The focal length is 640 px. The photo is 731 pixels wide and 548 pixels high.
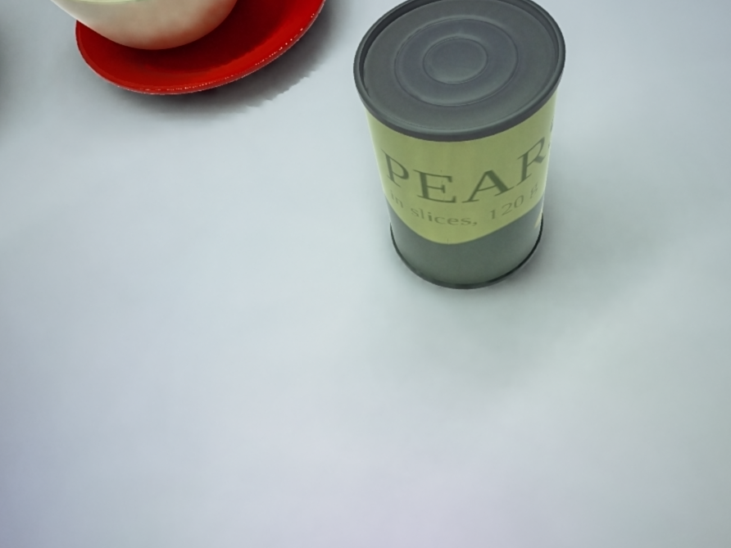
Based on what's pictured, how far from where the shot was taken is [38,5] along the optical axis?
0.271 meters

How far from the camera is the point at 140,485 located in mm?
161

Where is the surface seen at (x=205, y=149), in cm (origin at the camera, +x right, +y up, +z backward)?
(-5.4, 4.2, -21.4)

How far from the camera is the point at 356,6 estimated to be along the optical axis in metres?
0.237

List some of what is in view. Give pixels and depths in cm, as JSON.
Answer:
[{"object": "small can", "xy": [451, 228], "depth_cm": 14.8}]

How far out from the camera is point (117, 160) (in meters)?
0.218

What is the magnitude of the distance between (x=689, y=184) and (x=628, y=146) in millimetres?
21

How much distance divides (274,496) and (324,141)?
4.36 inches

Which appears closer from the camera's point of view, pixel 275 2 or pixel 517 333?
pixel 517 333

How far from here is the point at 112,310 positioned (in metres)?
0.188

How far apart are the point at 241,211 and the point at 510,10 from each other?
0.101 meters

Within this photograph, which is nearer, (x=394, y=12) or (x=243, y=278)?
(x=394, y=12)

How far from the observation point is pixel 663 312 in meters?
0.160

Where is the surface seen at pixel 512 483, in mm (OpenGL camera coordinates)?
(34, -48, -146)

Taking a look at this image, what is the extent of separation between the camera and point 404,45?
5.35 inches

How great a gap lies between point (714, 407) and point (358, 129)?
129 mm

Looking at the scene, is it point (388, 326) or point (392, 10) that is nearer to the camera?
point (392, 10)

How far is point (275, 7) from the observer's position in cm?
23.9
